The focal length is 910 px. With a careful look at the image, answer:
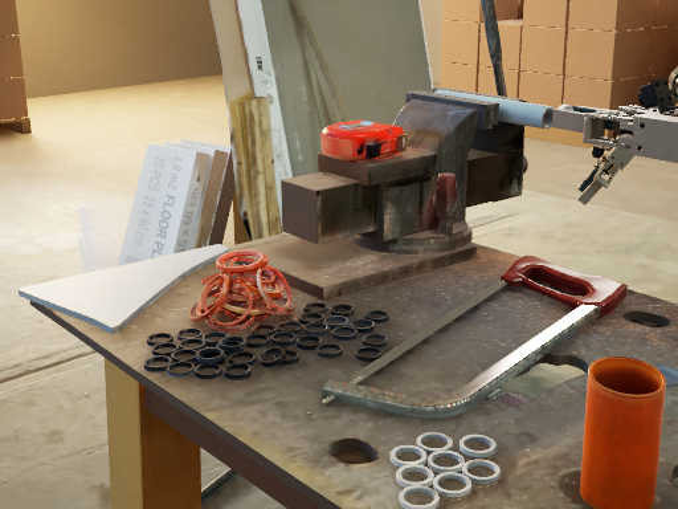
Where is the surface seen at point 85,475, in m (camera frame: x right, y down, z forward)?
(-0.591, 0.513, 2.129)

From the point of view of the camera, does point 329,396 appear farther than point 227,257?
No

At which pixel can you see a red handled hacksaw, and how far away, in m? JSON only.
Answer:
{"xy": [605, 289], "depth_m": 0.951}

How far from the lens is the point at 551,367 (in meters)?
2.61

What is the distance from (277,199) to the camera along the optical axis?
7.932 ft

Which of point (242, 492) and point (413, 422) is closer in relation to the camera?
point (413, 422)

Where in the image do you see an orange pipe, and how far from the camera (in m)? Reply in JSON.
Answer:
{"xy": [629, 434], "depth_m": 0.581}

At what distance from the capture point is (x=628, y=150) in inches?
72.99

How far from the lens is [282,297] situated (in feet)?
3.11

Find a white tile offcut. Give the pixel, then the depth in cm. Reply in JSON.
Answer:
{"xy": [89, 293], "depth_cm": 97.9}

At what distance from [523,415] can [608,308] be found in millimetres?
240

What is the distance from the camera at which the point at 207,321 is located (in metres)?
0.91

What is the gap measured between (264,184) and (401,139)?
1.36 metres

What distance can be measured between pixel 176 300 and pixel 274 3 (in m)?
1.58

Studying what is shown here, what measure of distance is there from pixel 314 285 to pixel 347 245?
5.45 inches

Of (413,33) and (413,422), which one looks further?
(413,33)

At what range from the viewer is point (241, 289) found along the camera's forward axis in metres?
0.94

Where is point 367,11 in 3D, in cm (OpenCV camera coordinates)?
(8.0, -68.0, 256.0)

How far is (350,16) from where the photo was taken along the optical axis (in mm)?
2529

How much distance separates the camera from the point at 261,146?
2382 millimetres
